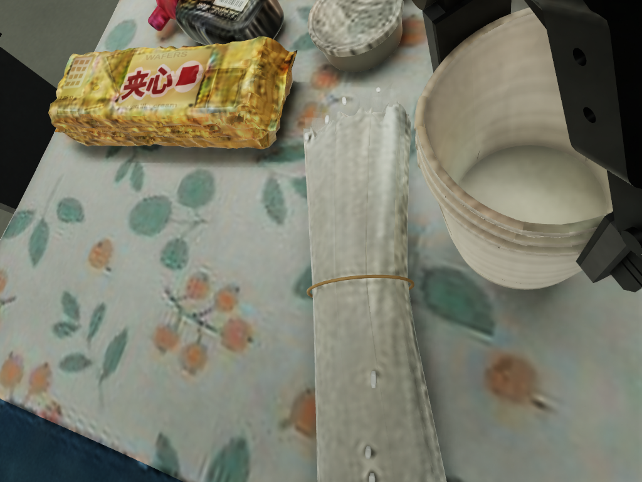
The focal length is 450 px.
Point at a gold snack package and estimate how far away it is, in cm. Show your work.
Pixel: (94, 105)
Endpoints: (171, 146), (173, 46)
Size in pixels = sqrt((173 - 171)^2 + (146 - 46)^2) = 100 px
True size: about 6.4 cm
Distance = focal length * true size / size in pixels = 450 * 6.4 / 100 = 28.8 cm
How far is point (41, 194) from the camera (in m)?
0.354
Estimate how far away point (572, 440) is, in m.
0.190
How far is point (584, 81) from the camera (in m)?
0.059
